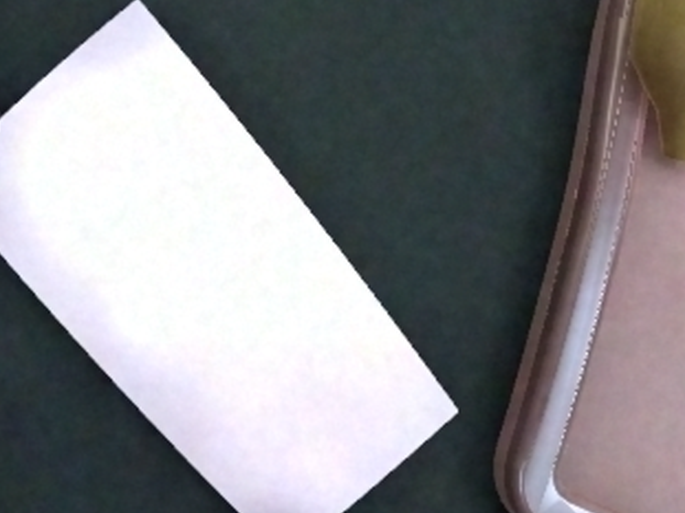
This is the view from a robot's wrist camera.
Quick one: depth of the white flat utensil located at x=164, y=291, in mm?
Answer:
127 millimetres.
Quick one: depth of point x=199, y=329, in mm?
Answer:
128 millimetres.
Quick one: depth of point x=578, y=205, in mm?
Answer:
134 millimetres.
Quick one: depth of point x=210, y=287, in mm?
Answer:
129 millimetres.
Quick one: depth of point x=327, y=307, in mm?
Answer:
133 millimetres.
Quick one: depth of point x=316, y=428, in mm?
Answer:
131 millimetres.
